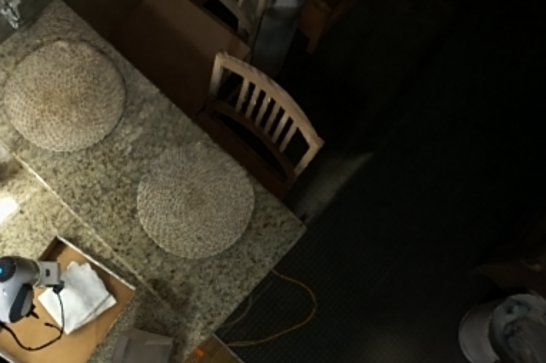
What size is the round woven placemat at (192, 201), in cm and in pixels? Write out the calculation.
True size ≈ 37.5 cm
Opposite edges: (137, 201), (252, 201)
Size in the image = 252 − 137 = 115 px
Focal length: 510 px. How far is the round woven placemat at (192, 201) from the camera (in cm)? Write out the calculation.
Depth = focal length × true size / size in the image = 510 × 37.5 / 115 = 166.3 cm
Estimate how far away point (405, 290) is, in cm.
268.4
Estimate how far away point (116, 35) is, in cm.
208.5
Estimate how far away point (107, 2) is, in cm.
205.2
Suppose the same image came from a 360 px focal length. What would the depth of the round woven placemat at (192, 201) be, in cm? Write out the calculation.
Depth = focal length × true size / size in the image = 360 × 37.5 / 115 = 117.4 cm
